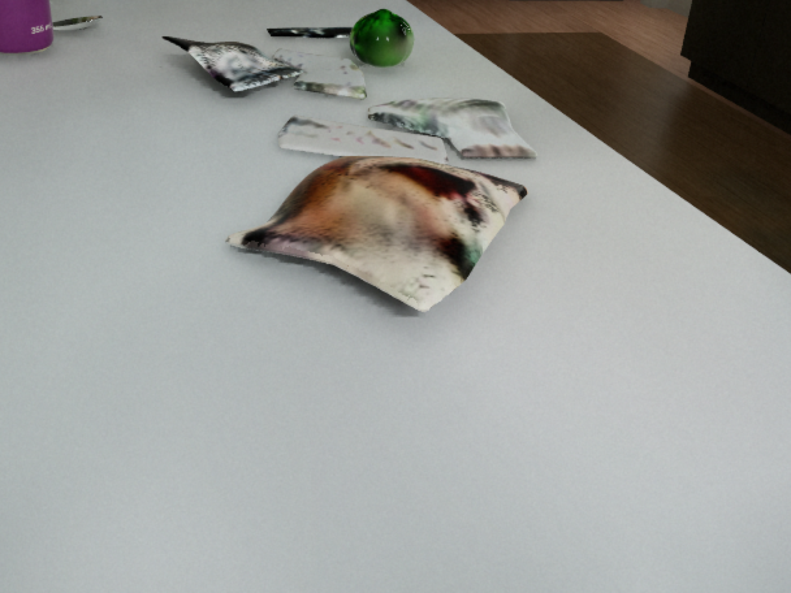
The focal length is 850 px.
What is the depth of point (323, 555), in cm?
31.4
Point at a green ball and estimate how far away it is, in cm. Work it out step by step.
Position in the image: (384, 48)
Opposite edges: (353, 25), (410, 54)
Span in pixels = sqrt((410 - 353)**2 + (54 - 25)**2) = 64 px
Actual span ~ 6.2 cm
Distance from the camera = focal length * actual span / span in pixels = 850 * 6.2 / 64 = 82.3 cm
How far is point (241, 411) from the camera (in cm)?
38.0
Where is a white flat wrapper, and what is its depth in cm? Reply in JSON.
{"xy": [479, 128], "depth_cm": 68.5}
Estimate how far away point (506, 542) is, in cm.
32.6
